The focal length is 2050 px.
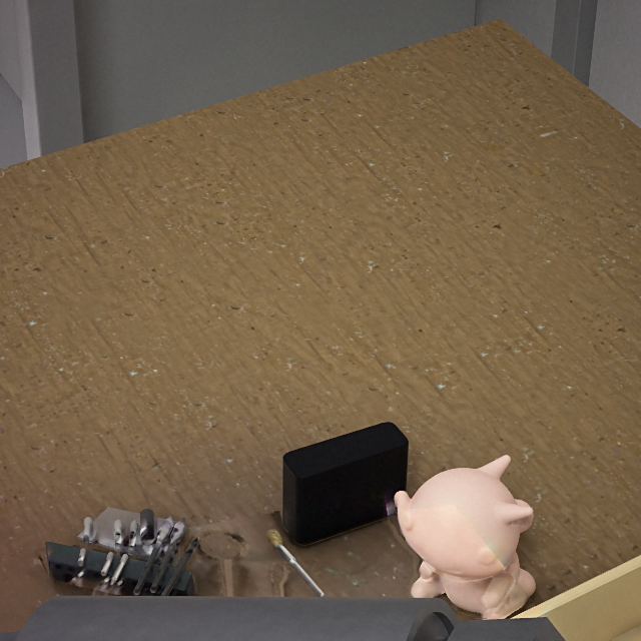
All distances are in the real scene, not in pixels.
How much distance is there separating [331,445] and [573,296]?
0.211m

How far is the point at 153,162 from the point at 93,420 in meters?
0.219

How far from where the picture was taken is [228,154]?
3.794 ft

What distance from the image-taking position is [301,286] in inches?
41.79

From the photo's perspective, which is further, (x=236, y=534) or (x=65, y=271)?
(x=65, y=271)

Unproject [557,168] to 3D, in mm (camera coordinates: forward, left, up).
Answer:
(1149, -133, 85)

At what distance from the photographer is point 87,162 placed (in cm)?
114.9

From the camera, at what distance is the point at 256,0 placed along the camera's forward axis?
147.2cm

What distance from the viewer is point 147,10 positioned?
1.432 meters

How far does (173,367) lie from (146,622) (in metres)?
0.569

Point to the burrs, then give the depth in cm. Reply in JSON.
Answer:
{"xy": [160, 537], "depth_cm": 89.9}

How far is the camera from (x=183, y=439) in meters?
0.968

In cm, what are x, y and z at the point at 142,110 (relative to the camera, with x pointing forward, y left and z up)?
(147.9, 12.8, 15.1)

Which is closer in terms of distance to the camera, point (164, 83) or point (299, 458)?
point (299, 458)

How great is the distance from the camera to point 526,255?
108.5cm

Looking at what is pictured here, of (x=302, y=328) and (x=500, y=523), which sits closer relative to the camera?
(x=500, y=523)

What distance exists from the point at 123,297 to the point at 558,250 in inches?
9.11

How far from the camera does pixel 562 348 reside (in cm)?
102.4
